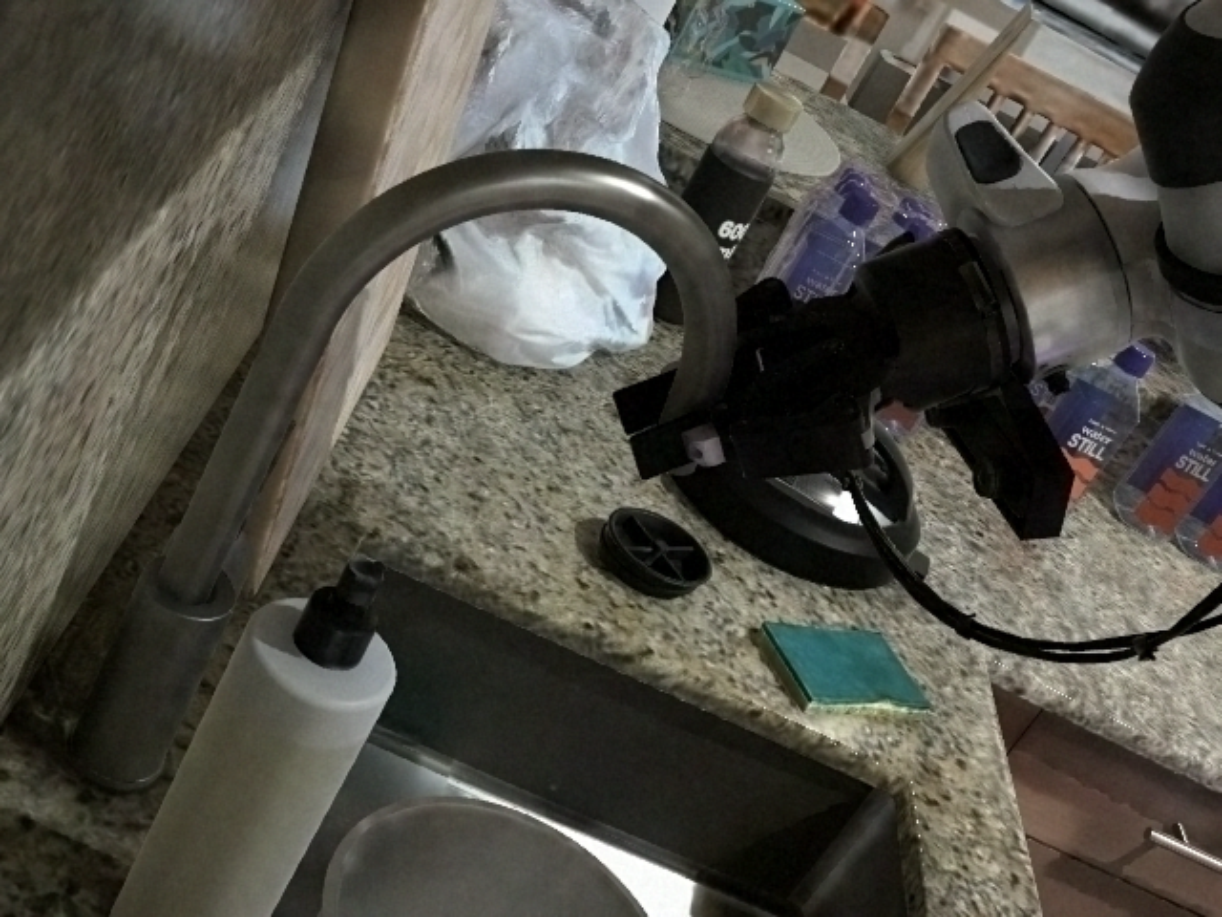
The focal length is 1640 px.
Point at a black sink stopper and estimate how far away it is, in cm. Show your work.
Pixel: (659, 572)
Edge pixels: (601, 529), (706, 581)
Span in pixels = √((706 − 601)² + (581 − 529)²) = 117 px
Real span ≈ 8.2 cm
Depth = focal length × real span / span in pixels = 1640 × 8.2 / 117 = 114.9 cm
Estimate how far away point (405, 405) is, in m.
1.184
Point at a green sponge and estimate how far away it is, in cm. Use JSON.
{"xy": [844, 675], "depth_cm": 113.6}
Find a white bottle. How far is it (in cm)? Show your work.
Pixel: (275, 786)
Edge pixels: (189, 748), (326, 812)
Span in pixels = √((326 − 189)² + (812 − 748)²) = 151 px
Real span ≈ 6.0 cm
Depth = focal length × real span / span in pixels = 1640 × 6.0 / 151 = 65.2 cm
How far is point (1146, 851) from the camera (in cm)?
139.1
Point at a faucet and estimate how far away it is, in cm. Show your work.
Pixel: (123, 723)
Edge pixels: (107, 654), (194, 693)
Span in pixels = √((194 − 107)² + (693 − 654)²) = 95 px
Real span ≈ 4.3 cm
Depth = focal length × real span / span in pixels = 1640 × 4.3 / 95 = 74.2 cm
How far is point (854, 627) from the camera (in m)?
1.228
